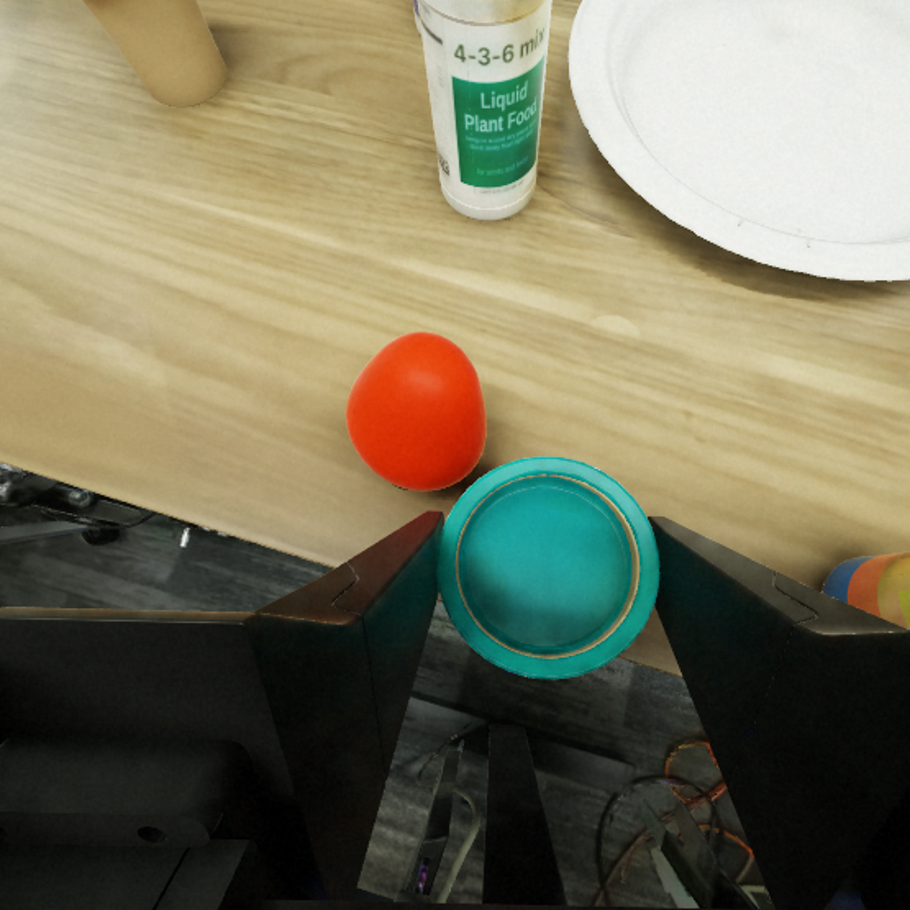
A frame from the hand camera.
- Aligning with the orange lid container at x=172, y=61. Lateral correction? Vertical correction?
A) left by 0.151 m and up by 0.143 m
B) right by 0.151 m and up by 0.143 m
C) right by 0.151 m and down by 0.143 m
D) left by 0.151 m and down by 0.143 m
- A)
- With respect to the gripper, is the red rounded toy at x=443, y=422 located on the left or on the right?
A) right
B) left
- B)
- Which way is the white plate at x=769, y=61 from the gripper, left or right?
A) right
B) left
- A)
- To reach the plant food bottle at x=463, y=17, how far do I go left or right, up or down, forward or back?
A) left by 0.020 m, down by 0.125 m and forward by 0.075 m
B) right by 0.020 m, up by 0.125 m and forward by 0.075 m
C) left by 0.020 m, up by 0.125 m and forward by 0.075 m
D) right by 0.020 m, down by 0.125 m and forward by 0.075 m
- C)
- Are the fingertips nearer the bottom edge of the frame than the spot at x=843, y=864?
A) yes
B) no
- B)
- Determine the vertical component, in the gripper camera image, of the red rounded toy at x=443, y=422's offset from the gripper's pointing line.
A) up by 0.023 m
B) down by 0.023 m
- A)
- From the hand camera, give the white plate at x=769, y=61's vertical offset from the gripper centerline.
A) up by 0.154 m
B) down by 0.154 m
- A)
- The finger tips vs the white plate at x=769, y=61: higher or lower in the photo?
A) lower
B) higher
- A)
